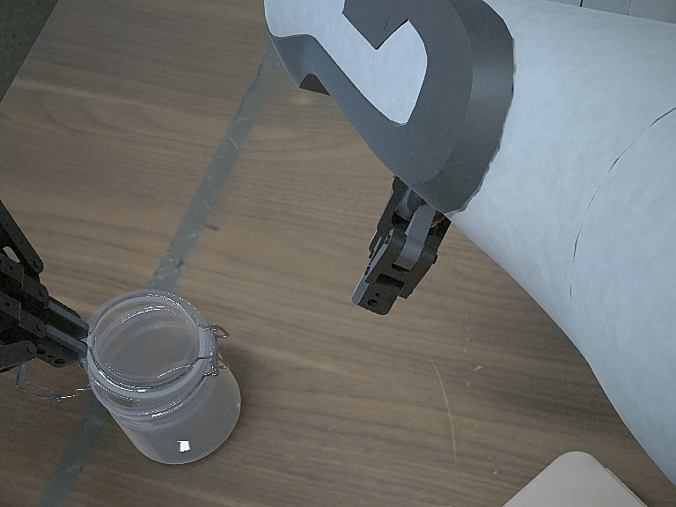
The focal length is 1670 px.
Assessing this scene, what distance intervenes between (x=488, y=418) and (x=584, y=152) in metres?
0.608

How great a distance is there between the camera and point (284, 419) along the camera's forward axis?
3.562 ft

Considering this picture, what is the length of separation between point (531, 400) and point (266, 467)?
0.176 meters

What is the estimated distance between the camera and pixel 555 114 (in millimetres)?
461

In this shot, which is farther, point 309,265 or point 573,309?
point 309,265

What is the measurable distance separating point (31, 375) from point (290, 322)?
0.634ft

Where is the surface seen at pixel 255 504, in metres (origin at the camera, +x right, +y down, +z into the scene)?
(-0.052, 0.160, 1.059)

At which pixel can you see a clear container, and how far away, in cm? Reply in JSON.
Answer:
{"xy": [141, 339], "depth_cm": 102.5}

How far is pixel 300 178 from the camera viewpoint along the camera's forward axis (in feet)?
3.892

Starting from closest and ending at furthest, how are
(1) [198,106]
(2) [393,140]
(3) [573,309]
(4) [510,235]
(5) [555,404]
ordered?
1. (3) [573,309]
2. (4) [510,235]
3. (2) [393,140]
4. (5) [555,404]
5. (1) [198,106]

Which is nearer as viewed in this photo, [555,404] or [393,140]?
[393,140]

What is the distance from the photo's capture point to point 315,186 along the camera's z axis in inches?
46.39

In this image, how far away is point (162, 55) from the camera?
1.293m

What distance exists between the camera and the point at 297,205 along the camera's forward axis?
46.23 inches

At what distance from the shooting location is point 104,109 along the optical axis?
4.208ft

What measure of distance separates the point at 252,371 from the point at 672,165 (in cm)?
73.2

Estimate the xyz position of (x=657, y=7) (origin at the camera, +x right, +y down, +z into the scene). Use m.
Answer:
(0.123, -0.095, 0.643)

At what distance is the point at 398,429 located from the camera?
41.54 inches
